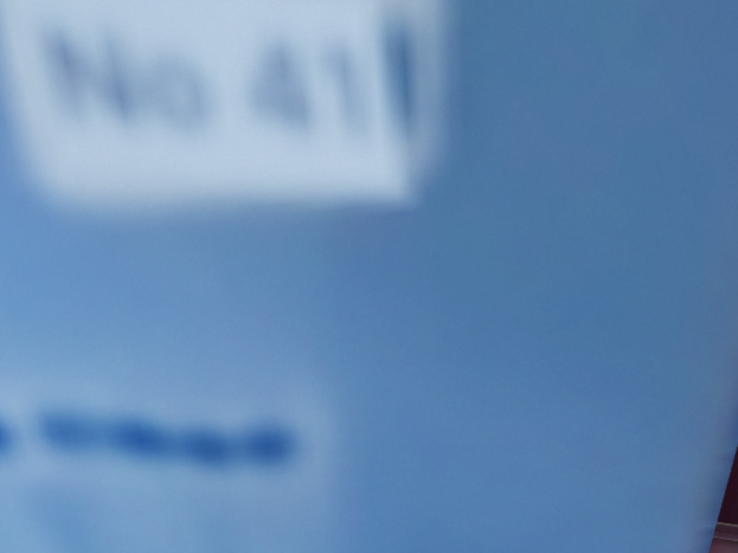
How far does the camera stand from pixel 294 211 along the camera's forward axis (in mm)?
79

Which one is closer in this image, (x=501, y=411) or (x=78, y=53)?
(x=78, y=53)

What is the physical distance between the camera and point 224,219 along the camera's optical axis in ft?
0.259

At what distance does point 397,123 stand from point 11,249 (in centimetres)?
3.3

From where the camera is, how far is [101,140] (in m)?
0.074

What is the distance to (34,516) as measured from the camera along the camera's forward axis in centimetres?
9.3

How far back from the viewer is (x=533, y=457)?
9.5 cm

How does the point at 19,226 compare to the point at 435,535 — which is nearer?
the point at 19,226

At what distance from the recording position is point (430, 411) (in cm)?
9.1

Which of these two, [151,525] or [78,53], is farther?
[151,525]

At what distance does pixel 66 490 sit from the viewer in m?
0.092

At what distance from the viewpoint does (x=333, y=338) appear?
86mm

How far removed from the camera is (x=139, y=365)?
0.085m

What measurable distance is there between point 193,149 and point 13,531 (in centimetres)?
4.4

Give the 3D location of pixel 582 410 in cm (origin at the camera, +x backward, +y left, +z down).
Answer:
(-9.2, -2.0, 1.2)

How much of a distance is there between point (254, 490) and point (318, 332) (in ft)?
0.062

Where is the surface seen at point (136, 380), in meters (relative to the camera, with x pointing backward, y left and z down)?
(-0.086, 0.020, 0.009)

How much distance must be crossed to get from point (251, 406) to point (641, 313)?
35 millimetres

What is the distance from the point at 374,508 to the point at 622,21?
5.0 centimetres

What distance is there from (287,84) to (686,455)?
5.3 cm

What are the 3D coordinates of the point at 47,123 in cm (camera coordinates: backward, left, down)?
(-7.3, 2.4, -1.2)
